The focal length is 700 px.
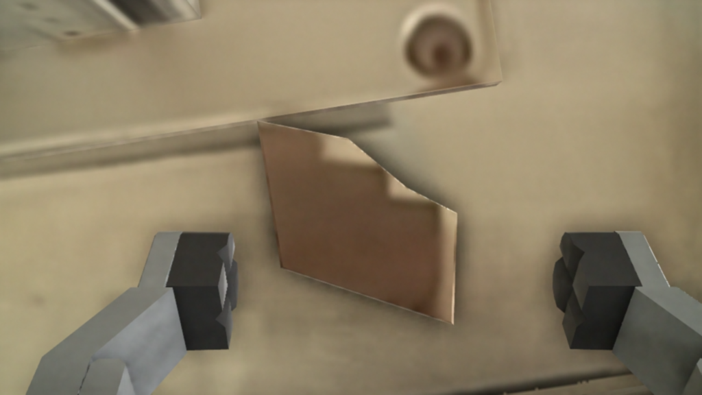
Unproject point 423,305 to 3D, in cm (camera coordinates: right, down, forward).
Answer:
(1.5, 2.3, 14.7)

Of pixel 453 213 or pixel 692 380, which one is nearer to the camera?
pixel 692 380

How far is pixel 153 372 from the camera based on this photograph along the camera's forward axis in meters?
0.128

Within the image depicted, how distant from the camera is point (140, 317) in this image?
119 mm

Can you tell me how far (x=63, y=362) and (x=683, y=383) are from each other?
0.104 metres

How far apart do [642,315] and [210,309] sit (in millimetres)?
78

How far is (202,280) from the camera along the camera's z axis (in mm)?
126

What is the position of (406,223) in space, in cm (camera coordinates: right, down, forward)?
(1.2, 0.5, 14.7)

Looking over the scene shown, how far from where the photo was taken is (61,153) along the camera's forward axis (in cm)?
16.2

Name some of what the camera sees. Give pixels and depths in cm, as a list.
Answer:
- brown block (330, 239): 14.7 cm

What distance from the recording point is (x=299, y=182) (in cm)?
14.7

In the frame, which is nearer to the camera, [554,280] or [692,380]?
[692,380]

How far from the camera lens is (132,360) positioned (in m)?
0.121

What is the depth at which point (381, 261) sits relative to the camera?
0.483 feet

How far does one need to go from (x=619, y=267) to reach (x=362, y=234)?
0.051 metres

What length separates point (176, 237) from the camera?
135mm
